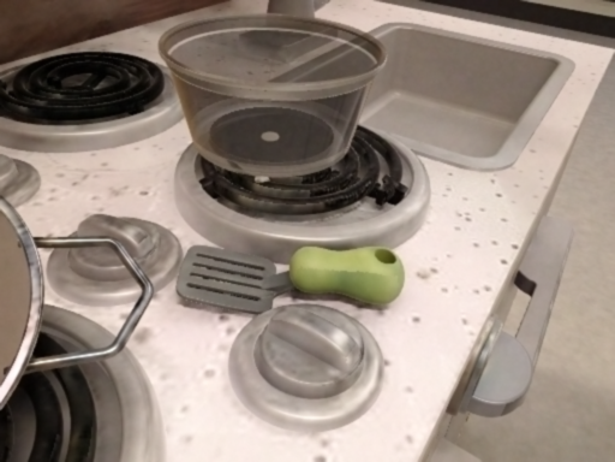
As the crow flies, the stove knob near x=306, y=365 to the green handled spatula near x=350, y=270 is five centimetres.
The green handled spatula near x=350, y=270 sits twenty-one centimetres from the camera.
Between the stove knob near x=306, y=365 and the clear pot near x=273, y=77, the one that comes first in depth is the stove knob.
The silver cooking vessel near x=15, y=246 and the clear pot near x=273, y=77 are twenty centimetres apart.
